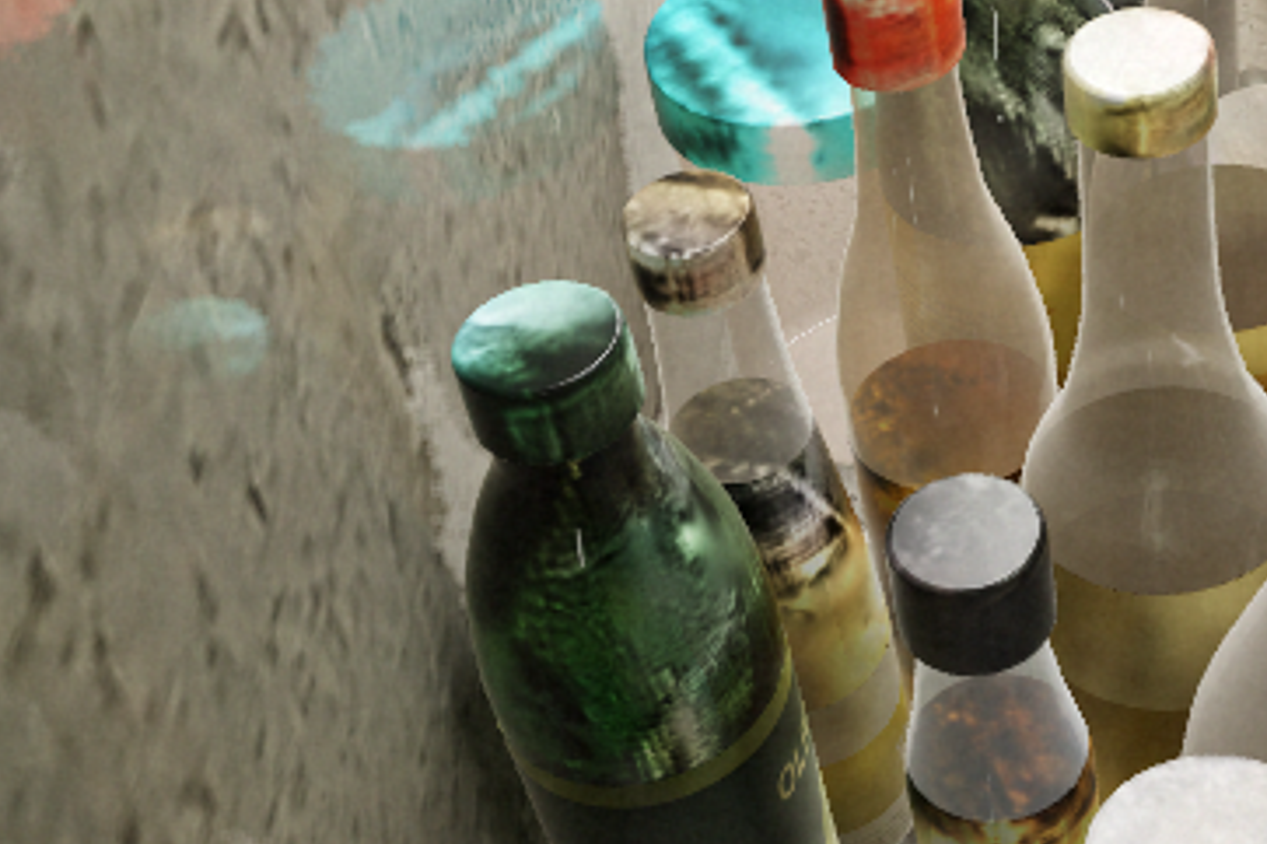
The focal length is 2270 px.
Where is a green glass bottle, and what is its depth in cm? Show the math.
Location: (582, 614)
Edge pixels: (500, 727), (780, 615)
Span in the image = sqrt((780 - 500)^2 + (727 - 615)^2) = 302 px
True span ≈ 6.2 cm
Depth = focal length * true span / span in the image = 2270 * 6.2 / 302 = 46.6 cm
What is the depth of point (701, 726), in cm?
45.9
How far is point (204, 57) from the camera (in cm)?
36.4
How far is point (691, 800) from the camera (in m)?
0.472
